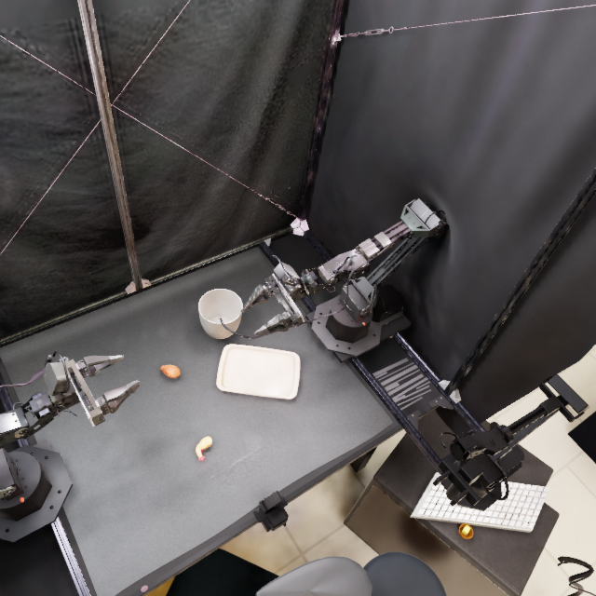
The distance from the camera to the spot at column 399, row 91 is 1.26 m.
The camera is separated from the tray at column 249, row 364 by 1.52 m.
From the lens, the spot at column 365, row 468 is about 2.17 m away.
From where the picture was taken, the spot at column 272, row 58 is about 1.31 m away.
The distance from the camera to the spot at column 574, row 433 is 2.34 m.
